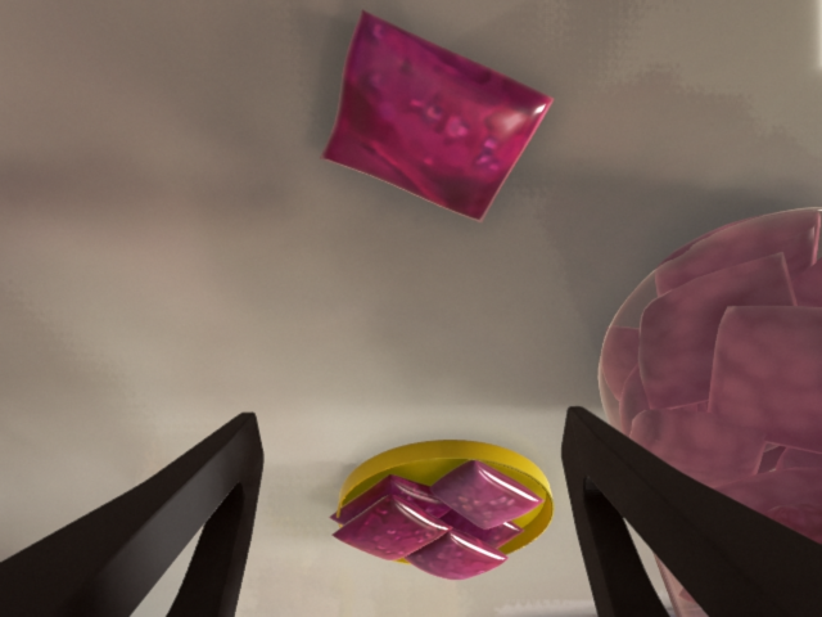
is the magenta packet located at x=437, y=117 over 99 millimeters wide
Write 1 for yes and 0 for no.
0
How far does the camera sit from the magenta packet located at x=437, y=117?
Somewhere near 142 millimeters.
